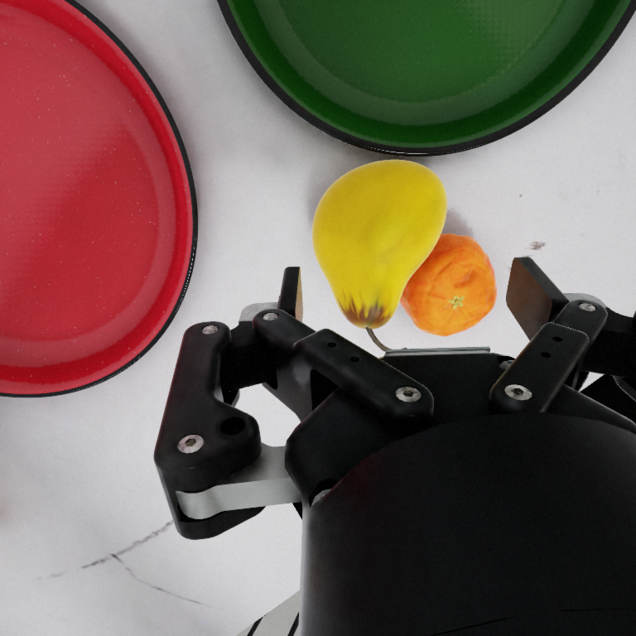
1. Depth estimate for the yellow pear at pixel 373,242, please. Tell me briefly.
Looking through the camera, the yellow pear at pixel 373,242 is about 23.5 cm away.
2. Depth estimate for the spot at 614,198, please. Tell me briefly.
Looking through the camera, the spot at 614,198 is about 29.6 cm away.
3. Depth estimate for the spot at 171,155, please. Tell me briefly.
Looking through the camera, the spot at 171,155 is about 27.5 cm away.
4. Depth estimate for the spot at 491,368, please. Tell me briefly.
Looking through the camera, the spot at 491,368 is about 12.8 cm away.
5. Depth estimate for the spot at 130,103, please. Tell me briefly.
Looking through the camera, the spot at 130,103 is about 27.7 cm away.
